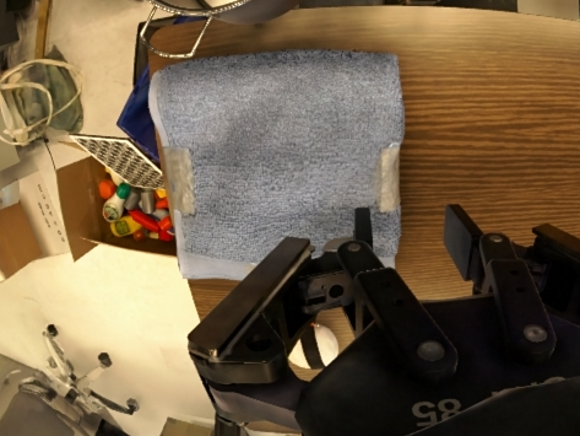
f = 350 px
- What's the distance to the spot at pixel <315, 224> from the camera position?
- 240 mm.
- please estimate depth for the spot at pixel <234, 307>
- 89 mm.
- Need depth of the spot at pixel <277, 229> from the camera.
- 241 mm.
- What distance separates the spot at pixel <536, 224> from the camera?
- 235 mm.
